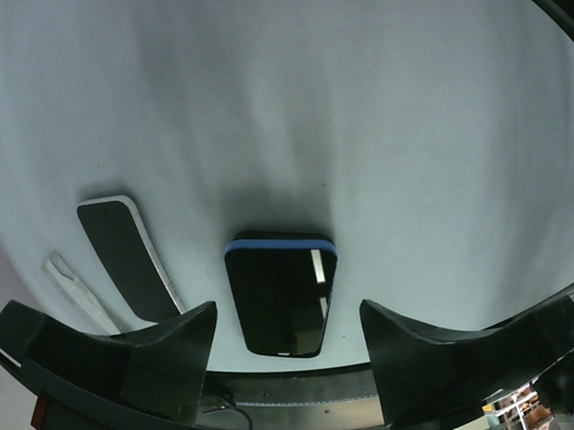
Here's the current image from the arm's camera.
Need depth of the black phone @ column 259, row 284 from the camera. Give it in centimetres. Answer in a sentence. Its depth is about 16.1 centimetres.
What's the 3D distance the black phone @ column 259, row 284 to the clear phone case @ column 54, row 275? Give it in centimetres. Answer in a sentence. I get 30.4 centimetres.
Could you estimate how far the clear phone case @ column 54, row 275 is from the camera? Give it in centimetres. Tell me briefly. Depth: 22.1 centimetres.
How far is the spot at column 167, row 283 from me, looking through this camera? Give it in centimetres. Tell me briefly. Looks like 19.1 centimetres.
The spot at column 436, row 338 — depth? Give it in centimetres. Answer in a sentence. The depth is 6.3 centimetres.
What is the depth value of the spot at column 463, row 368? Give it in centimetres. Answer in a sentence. The depth is 4.6 centimetres.
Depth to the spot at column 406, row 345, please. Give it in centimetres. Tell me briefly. Depth: 7.7 centimetres.
